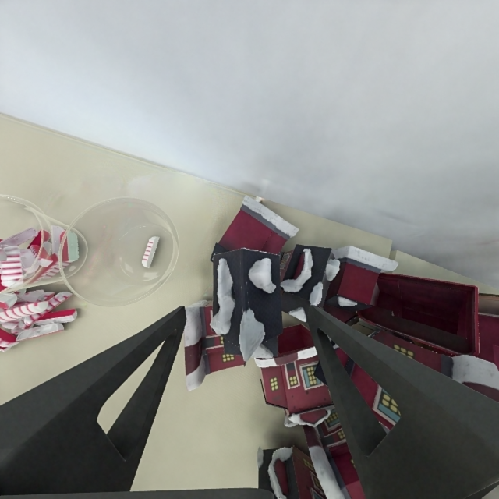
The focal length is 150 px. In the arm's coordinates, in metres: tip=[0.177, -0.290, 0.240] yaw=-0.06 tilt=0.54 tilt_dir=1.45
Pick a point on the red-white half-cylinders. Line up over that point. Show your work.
Red-white half-cylinders: at (45, 329)
Spot straight below the gripper: (242, 289)
Gap right in the picture: about -0.283 m
Gap up in the picture: about -0.057 m
Picture right, in the arm's axes = (cos(yaw), sin(yaw)) = (cos(-0.06), sin(-0.06)) = (0.998, -0.060)
Picture up, in the arm's axes = (-sin(yaw), cos(yaw)) = (0.060, 0.998)
Move = gap right * picture right + gap up * picture up = -0.283 * (0.998, -0.060) + (-0.057) * (0.060, 0.998) = (-0.286, -0.040) m
Goal = tip + move = (0.177, -0.290) + (-0.286, -0.040) = (-0.109, -0.330) m
Distance to move = sqrt((-0.286)^2 + (-0.040)^2) = 0.289 m
Lined up to begin with (within 0.02 m)? 0.289 >= 0.02, so no
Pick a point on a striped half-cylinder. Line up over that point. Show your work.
Striped half-cylinder: at (7, 314)
Spot straight below the gripper: (242, 289)
Gap right in the picture: about -0.306 m
Gap up in the picture: about -0.030 m
Picture right, in the arm's axes = (cos(yaw), sin(yaw)) = (cos(-0.06), sin(-0.06)) = (0.998, -0.060)
Picture up, in the arm's axes = (-sin(yaw), cos(yaw)) = (0.060, 0.998)
Move = gap right * picture right + gap up * picture up = -0.306 * (0.998, -0.060) + (-0.030) * (0.060, 0.998) = (-0.307, -0.012) m
Goal = tip + move = (0.177, -0.290) + (-0.307, -0.012) = (-0.130, -0.302) m
Distance to move = sqrt((-0.307)^2 + (-0.012)^2) = 0.307 m
Lined up to begin with (within 0.02 m)? 0.307 >= 0.02, so no
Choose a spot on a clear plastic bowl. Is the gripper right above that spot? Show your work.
Clear plastic bowl: at (107, 238)
Spot straight below the gripper: (242, 289)
Gap right in the picture: about -0.215 m
Gap up in the picture: about 0.078 m
Picture right, in the arm's axes = (cos(yaw), sin(yaw)) = (cos(-0.06), sin(-0.06)) = (0.998, -0.060)
Picture up, in the arm's axes = (-sin(yaw), cos(yaw)) = (0.060, 0.998)
Move = gap right * picture right + gap up * picture up = -0.215 * (0.998, -0.060) + 0.078 * (0.060, 0.998) = (-0.210, 0.091) m
Goal = tip + move = (0.177, -0.290) + (-0.210, 0.091) = (-0.033, -0.199) m
Distance to move = sqrt((-0.210)^2 + 0.091^2) = 0.229 m
Lined up (within 0.02 m)? 0.229 >= 0.02, so no
